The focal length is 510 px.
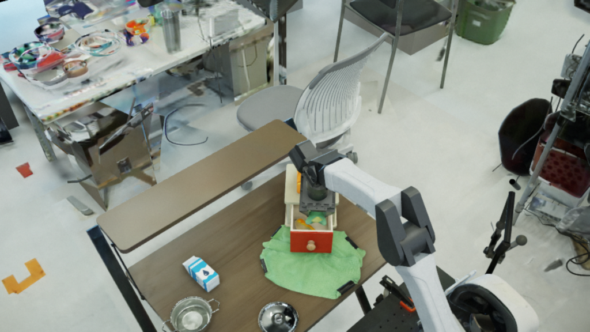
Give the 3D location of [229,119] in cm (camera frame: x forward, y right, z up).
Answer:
(293.3, -37.8, 26.6)

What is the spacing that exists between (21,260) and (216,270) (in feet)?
4.28

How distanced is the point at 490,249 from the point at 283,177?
2.098 ft

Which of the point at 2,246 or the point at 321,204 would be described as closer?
the point at 321,204

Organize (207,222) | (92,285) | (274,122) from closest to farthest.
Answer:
(207,222) < (274,122) < (92,285)

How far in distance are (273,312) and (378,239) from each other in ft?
1.39

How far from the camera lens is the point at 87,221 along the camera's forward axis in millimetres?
2378

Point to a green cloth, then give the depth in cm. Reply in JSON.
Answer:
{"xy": [341, 266], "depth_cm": 136.4}

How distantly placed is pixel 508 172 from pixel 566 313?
2.660 ft

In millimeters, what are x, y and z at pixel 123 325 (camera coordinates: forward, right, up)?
(2005, -673, -624)

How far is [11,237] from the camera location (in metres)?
2.30

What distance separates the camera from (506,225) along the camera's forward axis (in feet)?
3.96

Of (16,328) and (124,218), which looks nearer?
(124,218)

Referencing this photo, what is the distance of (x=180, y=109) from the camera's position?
299.4 cm

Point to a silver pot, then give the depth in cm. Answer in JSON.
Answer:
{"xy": [189, 309], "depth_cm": 126.9}

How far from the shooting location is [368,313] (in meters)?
1.26

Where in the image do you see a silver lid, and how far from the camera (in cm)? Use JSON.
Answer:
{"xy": [284, 321], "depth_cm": 124.3}

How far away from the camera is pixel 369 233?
1452 millimetres

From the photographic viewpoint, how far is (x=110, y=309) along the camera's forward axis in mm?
2052

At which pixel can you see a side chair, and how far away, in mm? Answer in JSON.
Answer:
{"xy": [417, 15], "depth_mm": 2821}

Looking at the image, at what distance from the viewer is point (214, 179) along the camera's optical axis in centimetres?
142.4
